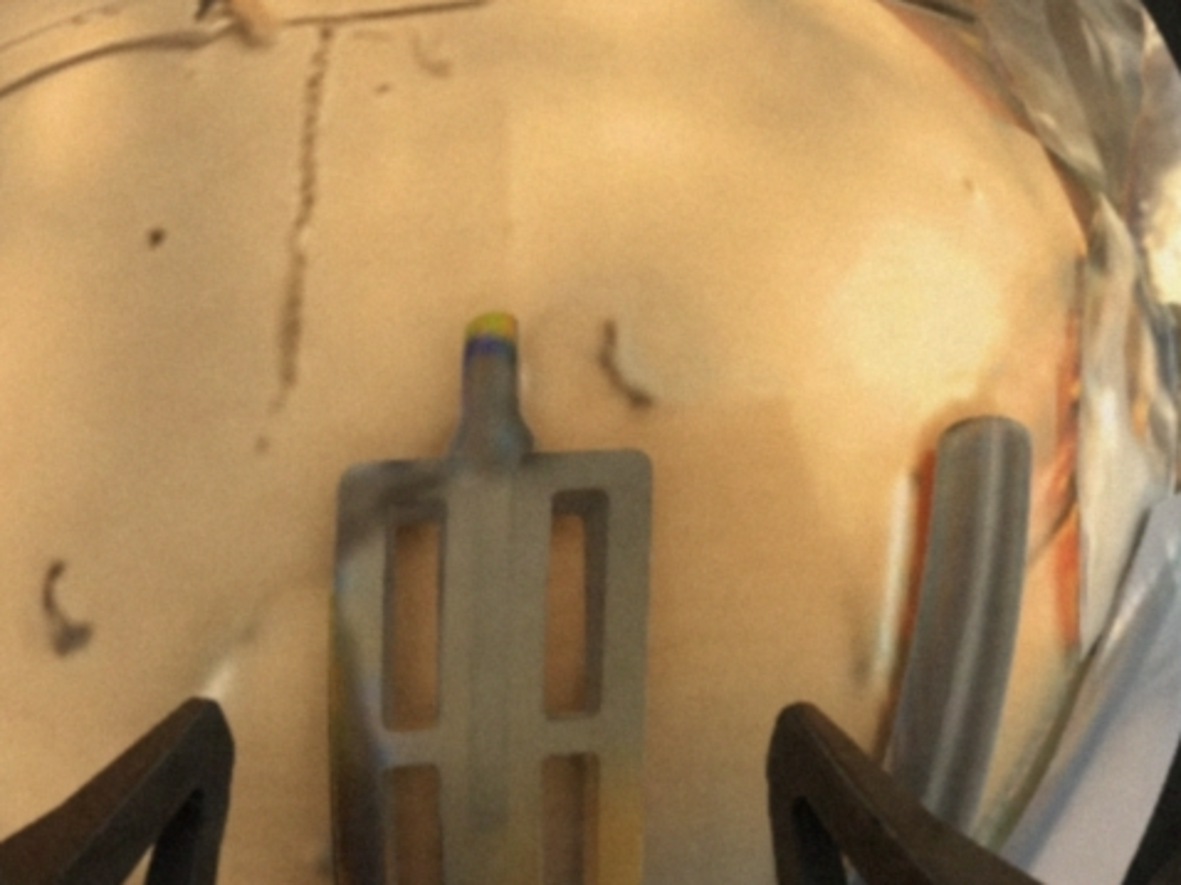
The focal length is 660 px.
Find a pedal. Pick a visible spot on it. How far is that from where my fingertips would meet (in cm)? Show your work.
Where the fingertips would meet: pixel (500, 737), depth ≈ 9.9 cm
Pedal: pixel (510, 485), depth ≈ 12.3 cm
Ahead = object depth - fingertip depth = 12.3 - 9.9 = 2.4 cm
Right of the fingertips ≈ 0.1 cm
Down from the fingertips ≈ -4.0 cm
Total distance = √(ahead² + right² + down²) = √(2.4² + 0.1² + (-4.0)²) = 4.7 cm
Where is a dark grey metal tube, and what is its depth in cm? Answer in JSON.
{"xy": [962, 700], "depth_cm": 11.9}
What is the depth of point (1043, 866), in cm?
11.6
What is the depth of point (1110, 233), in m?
0.164
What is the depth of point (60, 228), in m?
0.159
